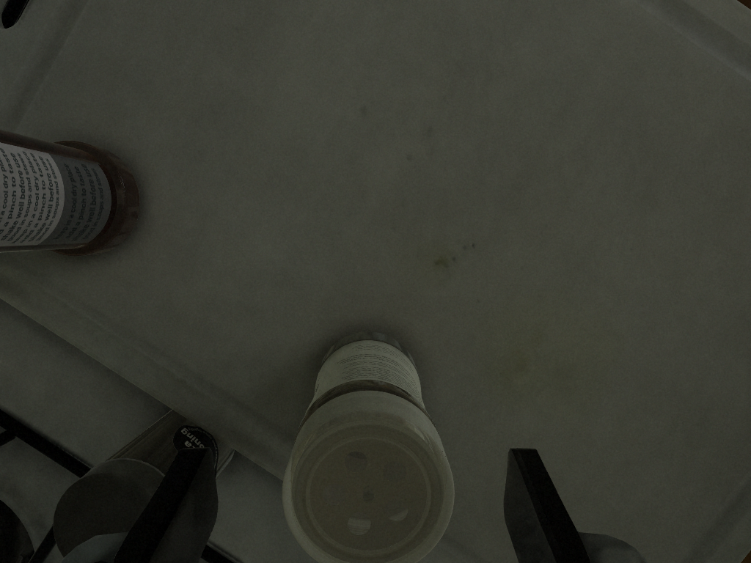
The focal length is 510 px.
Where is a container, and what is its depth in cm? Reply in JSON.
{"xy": [357, 486], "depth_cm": 12.8}
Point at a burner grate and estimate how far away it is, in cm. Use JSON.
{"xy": [71, 464], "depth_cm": 28.7}
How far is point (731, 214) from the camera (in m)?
0.222
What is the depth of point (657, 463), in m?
0.235
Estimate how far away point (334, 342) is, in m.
0.235
